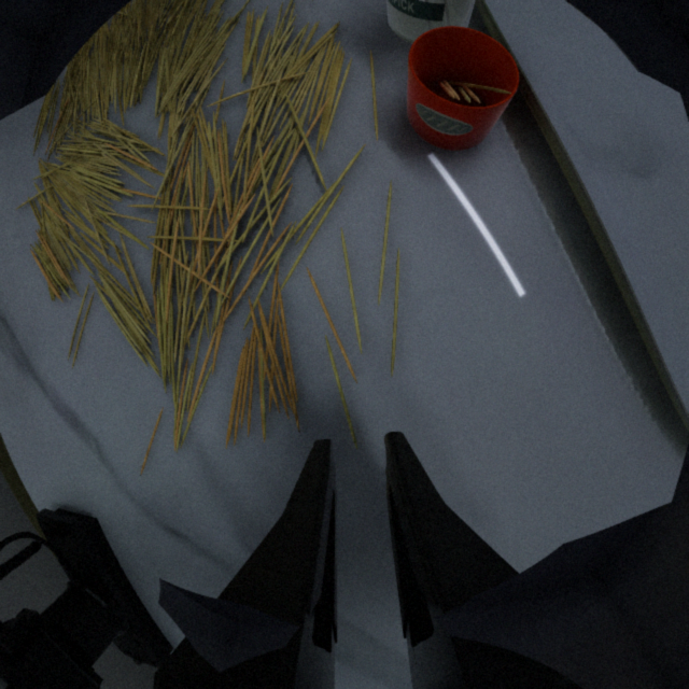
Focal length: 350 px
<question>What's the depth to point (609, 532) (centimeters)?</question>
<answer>1.2</answer>
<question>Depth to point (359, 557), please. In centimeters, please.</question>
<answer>18.6</answer>
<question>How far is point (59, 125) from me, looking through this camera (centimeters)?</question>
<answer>17.0</answer>
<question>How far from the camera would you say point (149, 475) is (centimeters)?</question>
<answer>19.8</answer>
